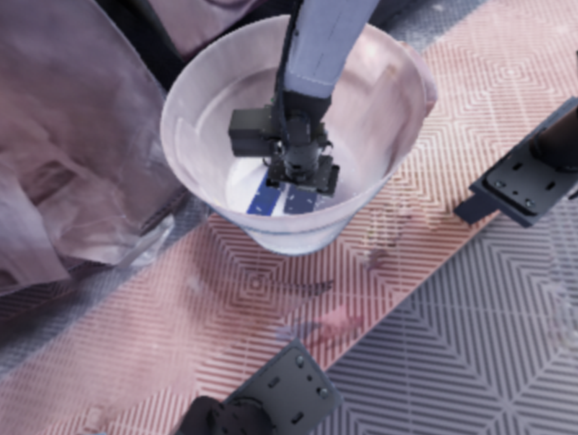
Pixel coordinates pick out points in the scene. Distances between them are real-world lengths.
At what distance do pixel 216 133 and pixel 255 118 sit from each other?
128mm

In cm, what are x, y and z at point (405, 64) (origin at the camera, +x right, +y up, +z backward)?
(13.4, 18.5, -31.5)

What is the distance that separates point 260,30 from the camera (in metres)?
0.36

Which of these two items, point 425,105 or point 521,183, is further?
point 521,183

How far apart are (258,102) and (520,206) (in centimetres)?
41.6

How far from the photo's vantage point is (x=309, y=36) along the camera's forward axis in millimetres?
212

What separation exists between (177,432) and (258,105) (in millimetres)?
474

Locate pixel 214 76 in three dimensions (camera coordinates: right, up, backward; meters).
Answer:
(-0.123, 0.226, -0.376)

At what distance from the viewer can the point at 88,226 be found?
0.46 meters

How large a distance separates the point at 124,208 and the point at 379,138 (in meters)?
0.51

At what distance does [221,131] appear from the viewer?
1.437 ft

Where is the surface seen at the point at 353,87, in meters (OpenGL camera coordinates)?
(0.095, 0.209, -0.405)

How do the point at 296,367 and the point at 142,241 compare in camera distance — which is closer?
the point at 296,367

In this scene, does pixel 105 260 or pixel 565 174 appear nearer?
pixel 565 174

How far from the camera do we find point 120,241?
523 millimetres

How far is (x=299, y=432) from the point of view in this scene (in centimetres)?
26.0

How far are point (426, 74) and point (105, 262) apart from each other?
68.8cm

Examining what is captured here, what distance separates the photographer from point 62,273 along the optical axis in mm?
431

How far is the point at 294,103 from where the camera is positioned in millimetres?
266

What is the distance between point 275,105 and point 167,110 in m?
0.15

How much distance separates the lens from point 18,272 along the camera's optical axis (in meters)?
0.37

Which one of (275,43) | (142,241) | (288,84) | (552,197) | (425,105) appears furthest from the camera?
(142,241)

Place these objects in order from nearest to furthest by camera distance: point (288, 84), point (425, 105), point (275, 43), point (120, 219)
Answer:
1. point (288, 84)
2. point (425, 105)
3. point (275, 43)
4. point (120, 219)
